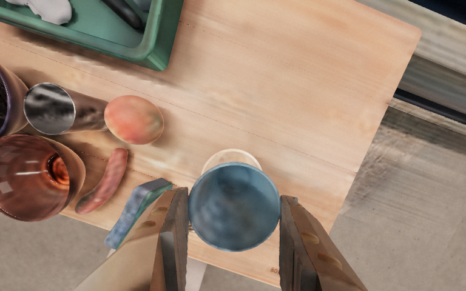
In the left-right direction, how far is the long handled dish brush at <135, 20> from the fingers, in centimetres?
left by 16.8 cm
sideways + vertical offset from gripper axis to the reddish-brown bowl at <35, 159>
(in centimetres)
left by 37.7 cm, up by 1.5 cm
How far left or right of the fingertips is the metal cup, in centimetres?
left by 28.7 cm
the 3d offset from hand to the round fruit at <132, 122> in hand frame
(in centimetres)
left by 14.6 cm, up by 8.2 cm, forward by 6.9 cm
